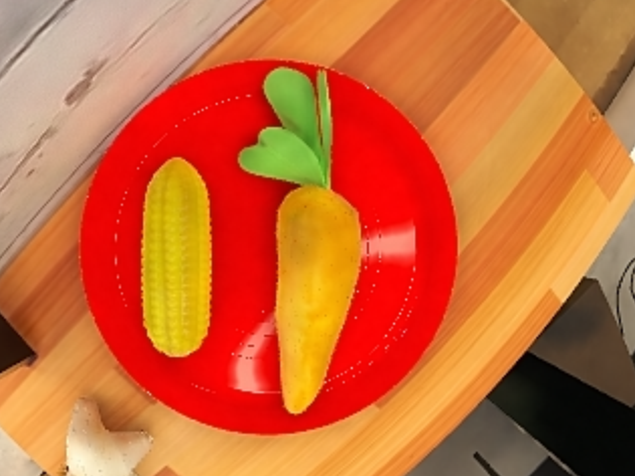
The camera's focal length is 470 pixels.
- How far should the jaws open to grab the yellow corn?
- I'd say 1.2 inches.
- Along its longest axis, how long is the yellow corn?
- Estimated 3.5 inches.
